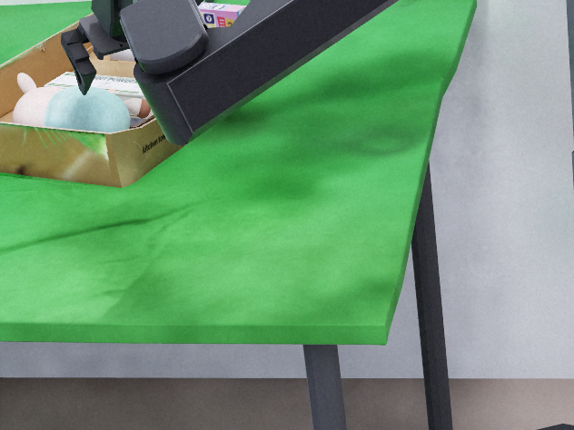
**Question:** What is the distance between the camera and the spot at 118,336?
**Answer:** Approx. 7.6 feet.

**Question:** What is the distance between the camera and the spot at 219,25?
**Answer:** Approx. 9.7 feet.

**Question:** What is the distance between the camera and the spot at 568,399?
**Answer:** Approx. 11.8 feet.

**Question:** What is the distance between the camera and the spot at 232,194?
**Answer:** Approx. 8.6 feet.

